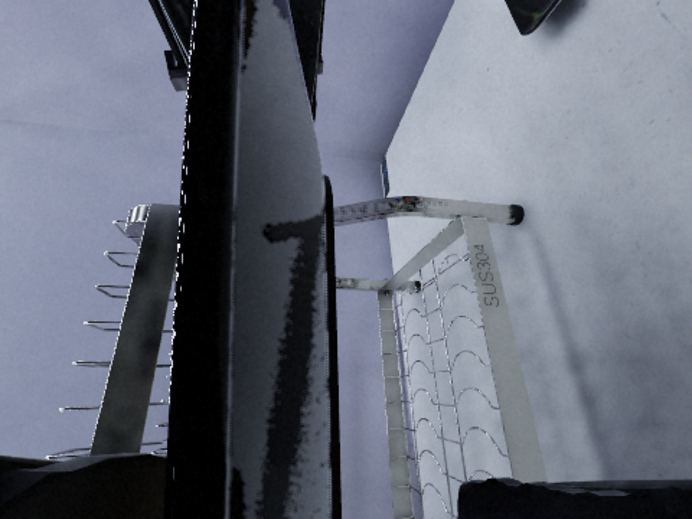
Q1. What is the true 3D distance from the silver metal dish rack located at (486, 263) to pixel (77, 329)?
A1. About 70.0cm.

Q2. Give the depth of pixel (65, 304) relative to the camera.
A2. About 59.3cm.

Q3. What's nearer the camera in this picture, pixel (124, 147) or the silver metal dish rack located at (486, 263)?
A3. The silver metal dish rack located at (486, 263).

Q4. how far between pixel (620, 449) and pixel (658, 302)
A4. About 11.6cm.

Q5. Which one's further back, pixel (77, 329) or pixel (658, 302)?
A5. Pixel (77, 329).

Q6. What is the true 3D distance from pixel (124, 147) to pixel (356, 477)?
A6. About 89.8cm.

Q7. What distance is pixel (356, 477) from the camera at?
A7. About 56.8cm.

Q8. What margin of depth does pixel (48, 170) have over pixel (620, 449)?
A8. About 46.9cm.

